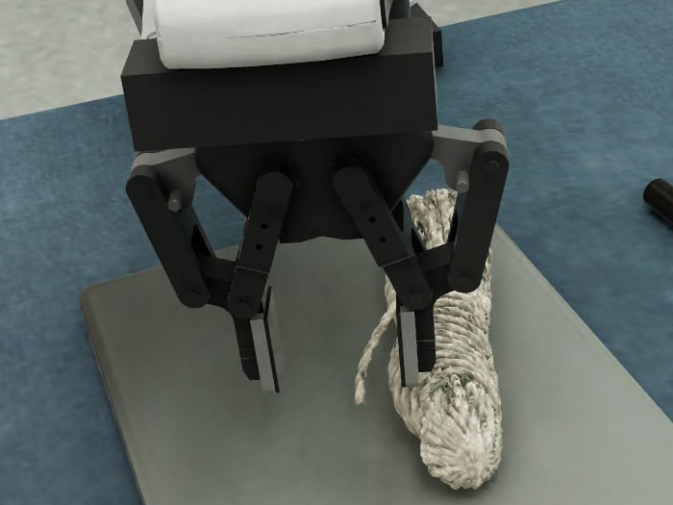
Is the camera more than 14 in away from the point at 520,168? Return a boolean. True
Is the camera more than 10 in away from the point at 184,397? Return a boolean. True
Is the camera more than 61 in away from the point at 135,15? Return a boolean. False
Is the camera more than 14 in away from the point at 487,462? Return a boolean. True
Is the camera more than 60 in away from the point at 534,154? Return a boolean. False
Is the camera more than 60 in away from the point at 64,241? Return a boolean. False
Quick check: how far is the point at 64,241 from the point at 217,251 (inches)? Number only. 4.0
